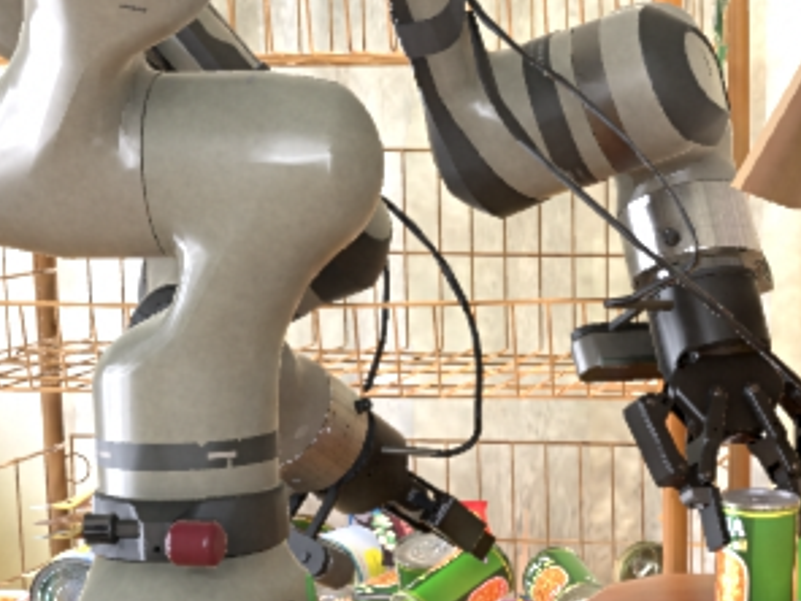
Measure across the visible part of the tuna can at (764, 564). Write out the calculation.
Actual size ≈ 5.1 cm
Endpoints: (717, 563), (798, 565)
Size in pixels = √((798 - 717)² + (565 - 563)²) = 81 px
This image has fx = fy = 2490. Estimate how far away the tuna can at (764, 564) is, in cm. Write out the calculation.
Depth = focal length × actual size / size in pixels = 2490 × 5.1 / 81 = 156.8 cm
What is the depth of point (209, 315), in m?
1.458
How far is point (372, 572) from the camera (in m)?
2.156
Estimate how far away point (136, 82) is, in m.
1.454
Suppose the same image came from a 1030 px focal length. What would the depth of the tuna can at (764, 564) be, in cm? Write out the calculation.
Depth = focal length × actual size / size in pixels = 1030 × 5.1 / 81 = 64.9 cm
